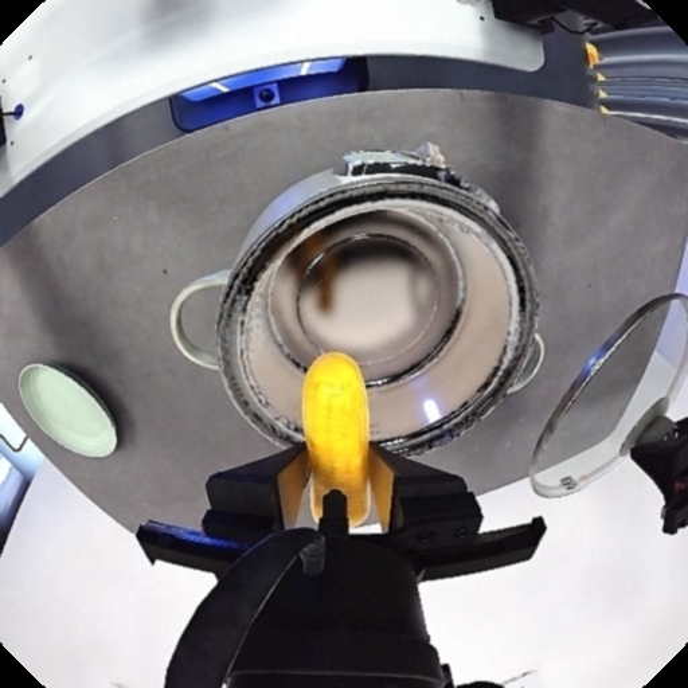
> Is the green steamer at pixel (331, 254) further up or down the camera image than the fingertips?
Up.
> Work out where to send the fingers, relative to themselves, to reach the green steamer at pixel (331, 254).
Left by 1cm / up by 11cm / forward by 10cm.
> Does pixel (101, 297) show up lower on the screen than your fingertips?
No.
